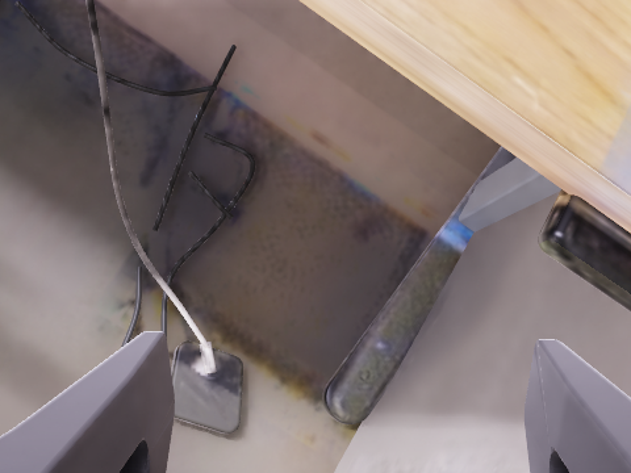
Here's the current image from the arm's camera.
Q1. For this image, is the flat gray plate at column 222, row 398 less than 450 mm away from the camera? Write 1 for yes and 0 for no.
A1. 0

Q2. Pixel column 17, row 167 vs pixel column 550, row 80: is the first one nearer the camera? Write 1 for yes and 0 for no.
A2. 0

Q3. Is the camera more than 800 mm away from pixel column 331, row 86? Write 1 for yes and 0 for no.
A3. 1

Q4. In this picture, how far from the camera is pixel column 420, row 251 in mm?
A4. Approximately 1307 mm

Q5. Please give distance of the flat gray plate at column 222, row 398 from pixel column 420, row 251. (Unit: mm)
A5. Approximately 388 mm

Q6. nearer the camera? pixel column 272, row 183 or pixel column 414, row 431
A6. Pixel column 414, row 431

Q7. If I'm looking through this camera, how far away is pixel column 623, row 314 in mm?
A7. Approximately 753 mm

